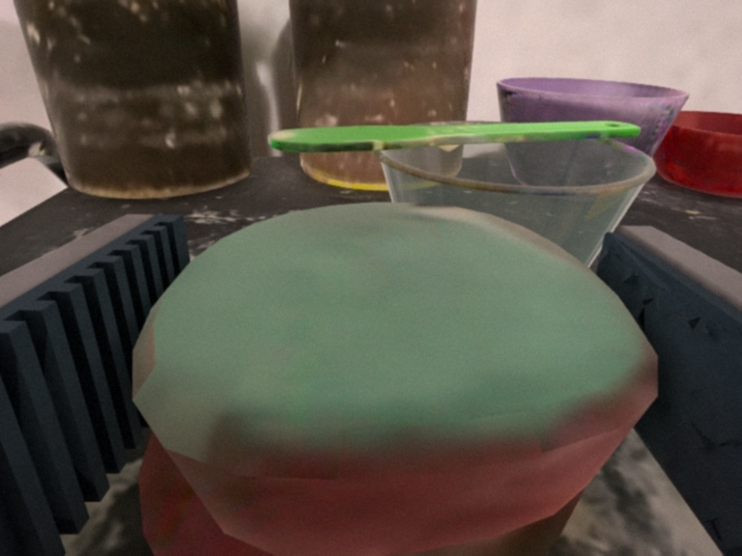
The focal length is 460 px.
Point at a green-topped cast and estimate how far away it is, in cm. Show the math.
Pixel: (452, 401)
Edge pixels: (132, 378), (657, 378)
Size in pixels = 657 − 132 = 525 px
Physical size ≈ 5.5 cm
Distance from the camera = focal length × physical size / size in pixels = 460 × 5.5 / 525 = 4.8 cm
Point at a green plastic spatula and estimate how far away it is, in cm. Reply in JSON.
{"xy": [601, 128], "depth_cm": 18.6}
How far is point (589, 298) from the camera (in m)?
0.06
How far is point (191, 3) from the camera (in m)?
0.25
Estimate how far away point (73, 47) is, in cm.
23.6
